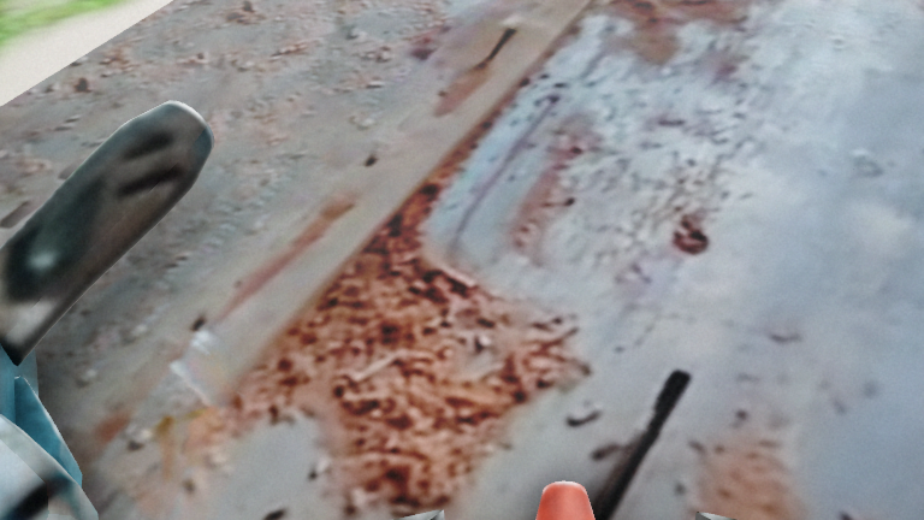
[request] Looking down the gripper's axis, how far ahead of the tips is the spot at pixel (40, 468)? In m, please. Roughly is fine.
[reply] ~0.05m.
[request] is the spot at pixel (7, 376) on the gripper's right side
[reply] No.
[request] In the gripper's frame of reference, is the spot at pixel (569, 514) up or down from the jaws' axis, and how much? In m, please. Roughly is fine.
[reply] Down 0.02m.
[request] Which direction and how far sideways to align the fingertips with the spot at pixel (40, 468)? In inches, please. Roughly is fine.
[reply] Left 6in.
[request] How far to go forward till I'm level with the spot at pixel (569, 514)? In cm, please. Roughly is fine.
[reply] ~8cm.
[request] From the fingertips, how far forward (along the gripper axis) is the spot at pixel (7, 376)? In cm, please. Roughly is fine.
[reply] ~9cm.
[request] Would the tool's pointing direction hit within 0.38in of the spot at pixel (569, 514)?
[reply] No.
